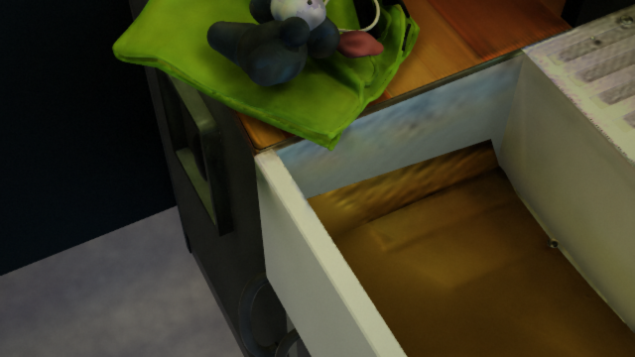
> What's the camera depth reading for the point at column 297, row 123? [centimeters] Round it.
~40cm.
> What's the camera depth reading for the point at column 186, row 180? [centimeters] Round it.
~80cm.
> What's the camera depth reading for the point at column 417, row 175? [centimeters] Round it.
~49cm.
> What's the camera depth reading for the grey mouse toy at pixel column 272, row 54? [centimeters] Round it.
~38cm.
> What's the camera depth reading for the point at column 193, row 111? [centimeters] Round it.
~57cm.
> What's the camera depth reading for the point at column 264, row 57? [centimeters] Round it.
~38cm.
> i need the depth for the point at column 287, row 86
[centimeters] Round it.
~42cm.
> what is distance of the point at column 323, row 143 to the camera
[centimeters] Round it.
~41cm.
